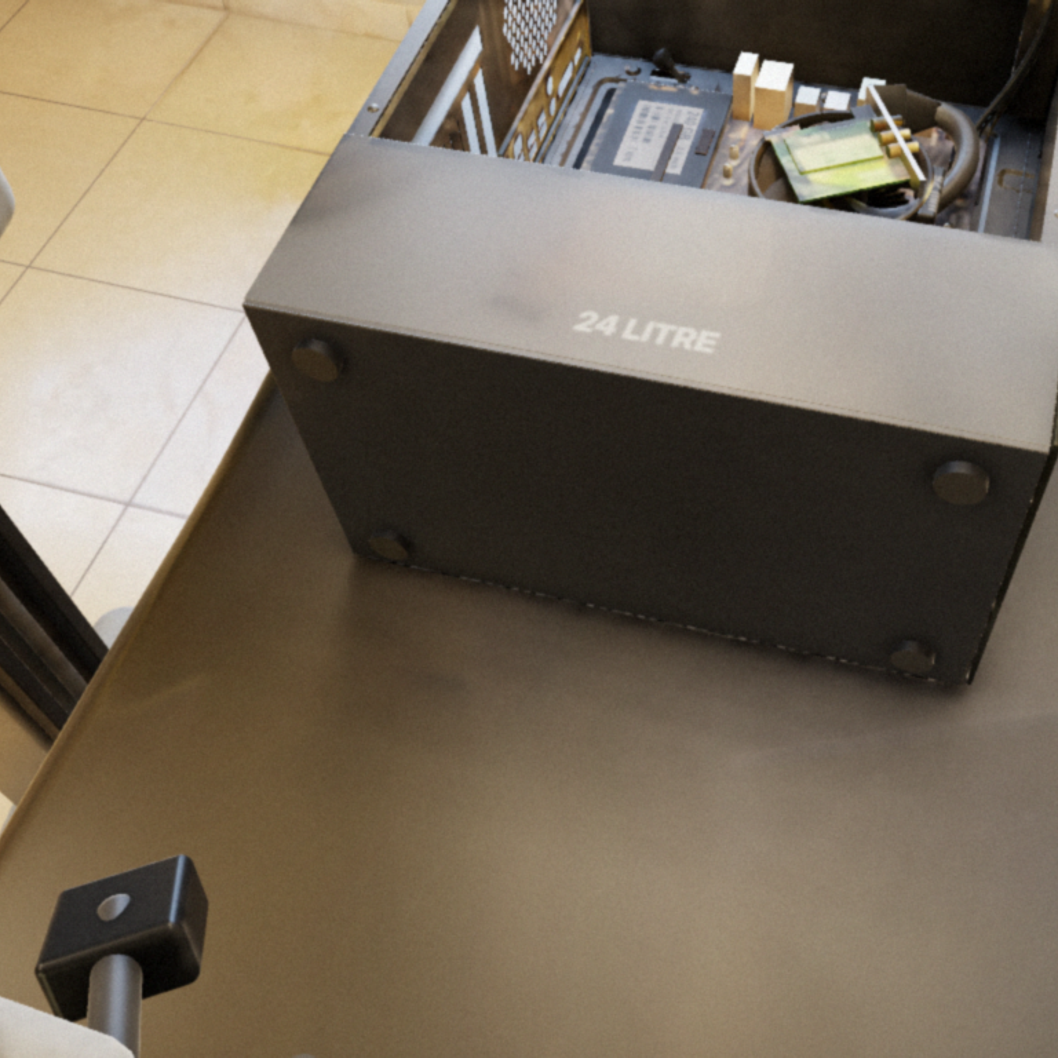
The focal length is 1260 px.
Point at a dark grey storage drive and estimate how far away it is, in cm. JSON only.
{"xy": [655, 109], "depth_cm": 80.7}
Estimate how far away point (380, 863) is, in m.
0.560
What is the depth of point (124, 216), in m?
2.031
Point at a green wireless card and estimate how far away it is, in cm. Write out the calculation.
Pixel: (828, 157)
Edge pixels: (791, 187), (910, 134)
Apparent size = √((910 − 791)² + (187 − 134)²) = 130 px
Actual size ≈ 7.7 cm
Distance from the camera = focal length × actual size / apparent size = 1260 × 7.7 / 130 = 74.6 cm
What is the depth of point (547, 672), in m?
0.613
